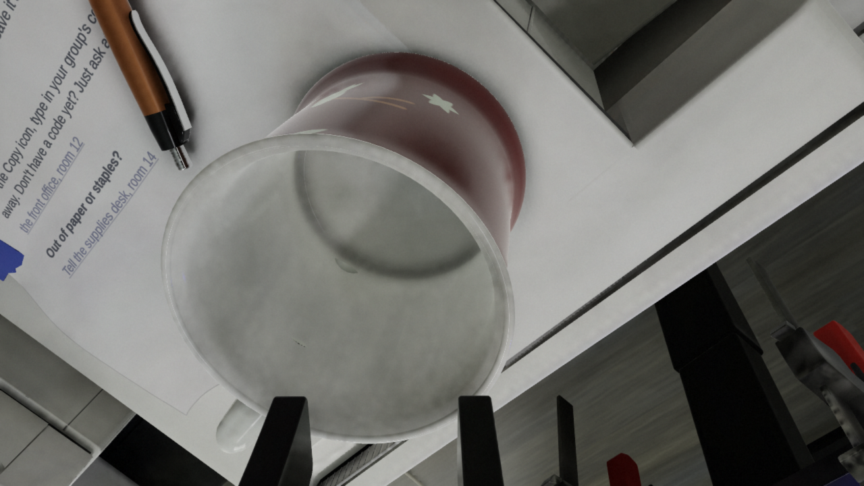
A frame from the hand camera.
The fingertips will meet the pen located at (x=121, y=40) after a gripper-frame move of 0.100 metres left, 0.080 metres up and 0.115 metres forward.
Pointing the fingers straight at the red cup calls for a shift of 0.033 metres left and 0.010 metres up.
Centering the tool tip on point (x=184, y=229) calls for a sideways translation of 0.052 metres left.
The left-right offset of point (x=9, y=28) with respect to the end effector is 0.153 metres left.
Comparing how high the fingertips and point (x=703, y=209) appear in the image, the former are lower.
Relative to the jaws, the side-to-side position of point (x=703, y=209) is 0.110 metres right.
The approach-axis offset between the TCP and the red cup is 0.115 metres.
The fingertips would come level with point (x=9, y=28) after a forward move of 0.137 metres.
